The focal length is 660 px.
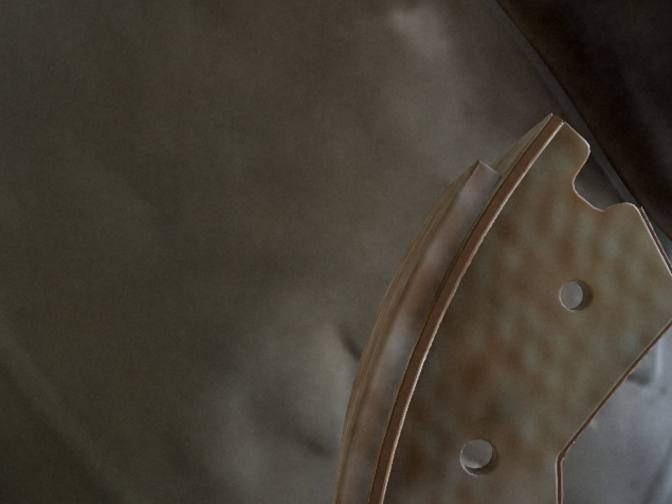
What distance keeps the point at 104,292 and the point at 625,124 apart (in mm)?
121

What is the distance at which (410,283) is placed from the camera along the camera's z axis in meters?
0.08

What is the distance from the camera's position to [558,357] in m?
0.10

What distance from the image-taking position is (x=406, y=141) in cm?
14.8

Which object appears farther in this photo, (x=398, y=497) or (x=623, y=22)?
(x=623, y=22)

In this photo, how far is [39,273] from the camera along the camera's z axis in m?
0.13

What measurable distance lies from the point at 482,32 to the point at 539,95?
0.068 feet

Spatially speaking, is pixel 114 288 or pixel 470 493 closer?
pixel 470 493

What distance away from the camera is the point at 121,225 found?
0.13 meters

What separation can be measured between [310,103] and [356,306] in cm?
4.5

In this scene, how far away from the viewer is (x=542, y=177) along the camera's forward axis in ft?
0.32

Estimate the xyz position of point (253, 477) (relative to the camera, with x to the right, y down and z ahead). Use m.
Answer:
(-0.017, 0.047, 0.138)

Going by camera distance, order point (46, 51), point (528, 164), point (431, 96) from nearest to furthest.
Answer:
point (528, 164)
point (46, 51)
point (431, 96)

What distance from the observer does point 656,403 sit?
168 mm

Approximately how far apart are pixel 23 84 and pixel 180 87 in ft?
0.10

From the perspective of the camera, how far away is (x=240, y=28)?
138 millimetres

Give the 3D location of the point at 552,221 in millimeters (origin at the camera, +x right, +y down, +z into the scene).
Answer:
(32, -4, 97)

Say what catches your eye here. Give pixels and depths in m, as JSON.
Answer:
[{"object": "mottled tan brake shoe", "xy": [478, 275], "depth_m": 0.097}]
